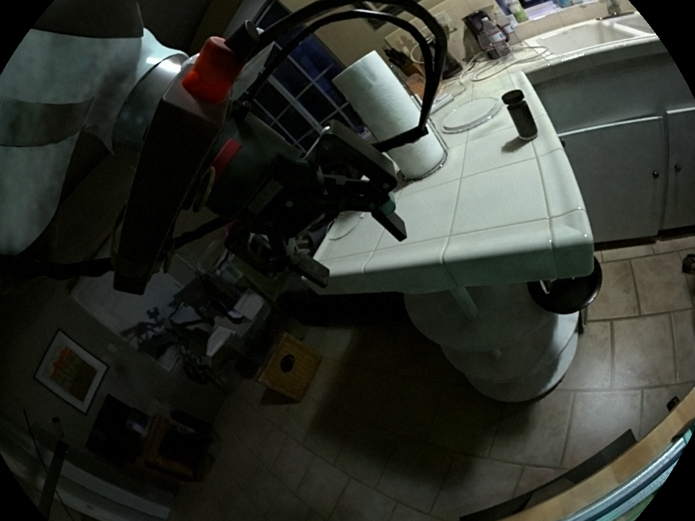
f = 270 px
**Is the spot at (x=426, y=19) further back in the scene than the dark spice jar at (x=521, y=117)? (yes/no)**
No.

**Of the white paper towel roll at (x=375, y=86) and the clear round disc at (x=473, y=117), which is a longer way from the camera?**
My answer is the clear round disc.

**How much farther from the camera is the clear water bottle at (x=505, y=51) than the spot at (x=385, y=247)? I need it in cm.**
23.2 cm more distance.

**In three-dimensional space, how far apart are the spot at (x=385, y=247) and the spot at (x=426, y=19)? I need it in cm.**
41.7 cm

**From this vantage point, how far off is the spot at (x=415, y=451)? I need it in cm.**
I'd say 96.6 cm.

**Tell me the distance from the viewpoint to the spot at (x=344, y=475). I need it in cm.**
Around 106.1 cm.

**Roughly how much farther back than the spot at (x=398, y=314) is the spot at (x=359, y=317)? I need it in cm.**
26.7 cm, approximately.

